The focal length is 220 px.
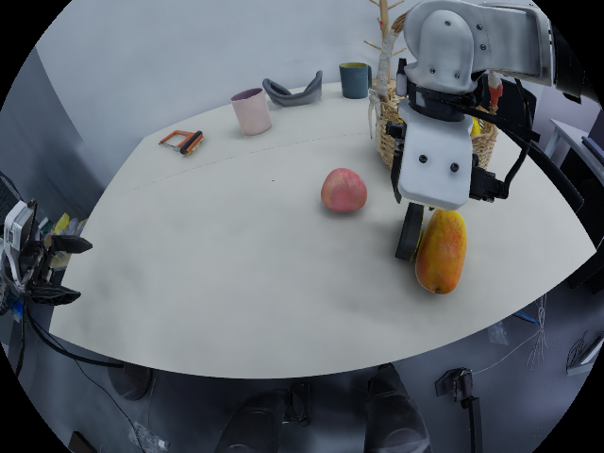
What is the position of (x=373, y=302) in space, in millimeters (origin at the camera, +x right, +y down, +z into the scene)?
(75, 80, 218)

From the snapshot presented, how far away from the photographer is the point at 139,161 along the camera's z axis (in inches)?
22.28

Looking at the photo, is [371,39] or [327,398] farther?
[327,398]

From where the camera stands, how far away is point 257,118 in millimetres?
448

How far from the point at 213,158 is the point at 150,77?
0.52 metres

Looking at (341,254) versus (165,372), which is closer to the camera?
(341,254)

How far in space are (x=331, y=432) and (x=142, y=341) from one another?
856 millimetres

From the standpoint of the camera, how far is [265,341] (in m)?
0.21

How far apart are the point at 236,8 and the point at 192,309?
2.590 ft

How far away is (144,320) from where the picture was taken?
0.784ft

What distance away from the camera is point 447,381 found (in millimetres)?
608

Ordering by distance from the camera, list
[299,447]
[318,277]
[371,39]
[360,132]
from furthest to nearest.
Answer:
[299,447], [371,39], [360,132], [318,277]

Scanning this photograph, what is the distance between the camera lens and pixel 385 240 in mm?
262

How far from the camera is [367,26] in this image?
0.50 m

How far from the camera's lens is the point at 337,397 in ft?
2.35

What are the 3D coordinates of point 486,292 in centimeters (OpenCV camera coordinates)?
(21.8, 7.8, 19.1)

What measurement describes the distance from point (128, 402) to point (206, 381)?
0.62m
